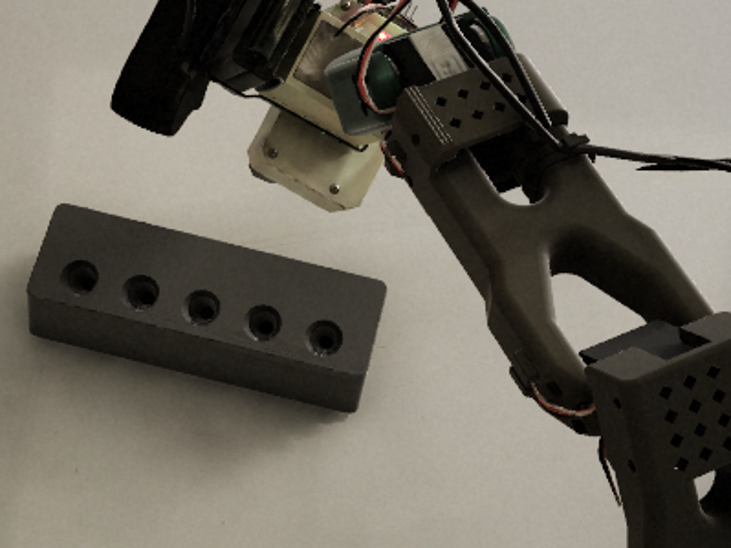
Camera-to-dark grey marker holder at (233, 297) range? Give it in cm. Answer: 85.1 centimetres
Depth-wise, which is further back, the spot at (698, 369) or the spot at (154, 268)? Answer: The spot at (154, 268)
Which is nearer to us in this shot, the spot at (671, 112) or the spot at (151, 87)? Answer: The spot at (151, 87)
